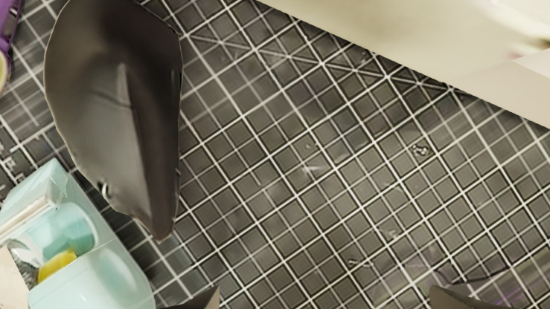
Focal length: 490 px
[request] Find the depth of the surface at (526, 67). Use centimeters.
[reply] 19.6 centimeters
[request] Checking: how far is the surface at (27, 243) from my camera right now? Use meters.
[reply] 0.228 meters
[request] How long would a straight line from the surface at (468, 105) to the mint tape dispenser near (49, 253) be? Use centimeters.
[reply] 22.6 centimeters
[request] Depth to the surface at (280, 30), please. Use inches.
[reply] 10.0 inches
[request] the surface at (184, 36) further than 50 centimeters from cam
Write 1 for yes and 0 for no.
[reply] 0
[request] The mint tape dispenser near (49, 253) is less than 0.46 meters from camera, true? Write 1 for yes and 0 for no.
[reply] 1
